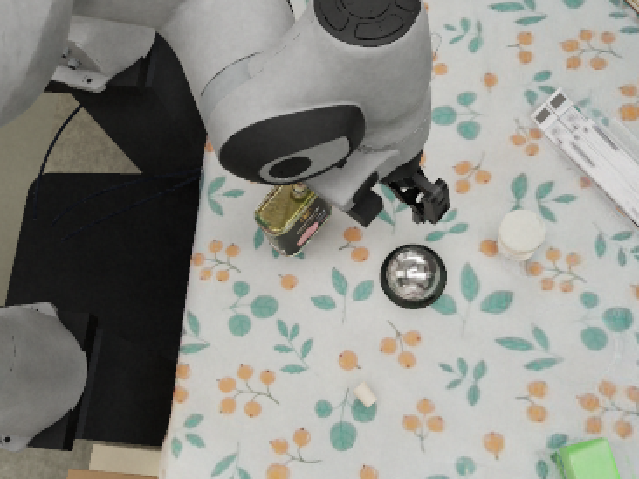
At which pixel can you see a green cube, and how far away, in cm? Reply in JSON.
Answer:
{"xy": [603, 474], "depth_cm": 73.8}

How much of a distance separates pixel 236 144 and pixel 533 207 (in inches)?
20.65

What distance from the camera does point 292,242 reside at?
868 mm

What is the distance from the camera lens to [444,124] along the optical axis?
943 millimetres

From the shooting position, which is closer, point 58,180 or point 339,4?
point 339,4

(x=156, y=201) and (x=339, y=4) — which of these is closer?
(x=339, y=4)

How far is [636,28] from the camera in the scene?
953 millimetres

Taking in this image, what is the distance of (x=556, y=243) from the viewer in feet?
2.863

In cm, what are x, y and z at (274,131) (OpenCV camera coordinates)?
(-3.0, -7.4, 47.9)

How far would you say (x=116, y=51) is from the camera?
3.210 feet

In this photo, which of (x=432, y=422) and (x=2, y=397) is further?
(x=432, y=422)

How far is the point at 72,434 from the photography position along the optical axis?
0.868 m

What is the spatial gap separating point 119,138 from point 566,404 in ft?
2.753

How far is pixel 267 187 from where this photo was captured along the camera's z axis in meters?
0.947

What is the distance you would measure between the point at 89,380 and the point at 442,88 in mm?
611

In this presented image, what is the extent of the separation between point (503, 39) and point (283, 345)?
0.521m

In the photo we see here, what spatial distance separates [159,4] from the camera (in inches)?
19.50

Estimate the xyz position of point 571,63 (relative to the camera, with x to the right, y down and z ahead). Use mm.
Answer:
(345, -240, 949)
